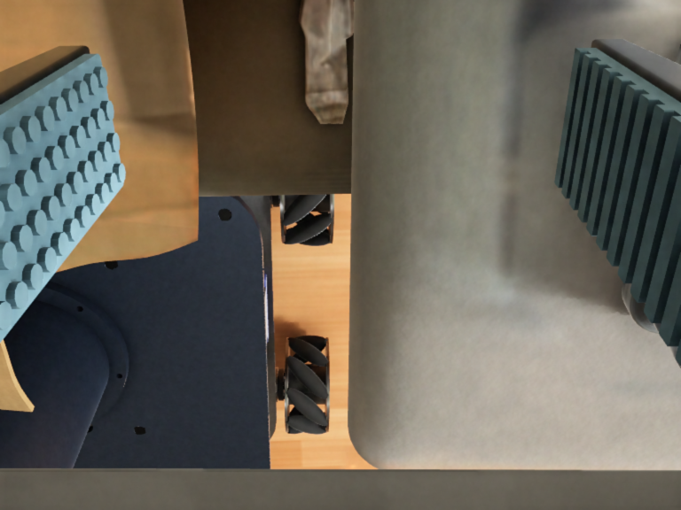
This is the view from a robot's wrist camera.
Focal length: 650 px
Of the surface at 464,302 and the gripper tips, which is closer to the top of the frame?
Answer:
The gripper tips
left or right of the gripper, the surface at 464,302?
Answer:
Right
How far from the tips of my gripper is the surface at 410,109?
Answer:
6.6 cm
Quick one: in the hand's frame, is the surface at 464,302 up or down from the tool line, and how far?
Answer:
7.9 cm down
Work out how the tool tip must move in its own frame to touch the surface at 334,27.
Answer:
0.8 cm to the left, 3.6 cm down, 28.0 cm forward
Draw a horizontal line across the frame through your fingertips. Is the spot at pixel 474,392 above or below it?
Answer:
Below
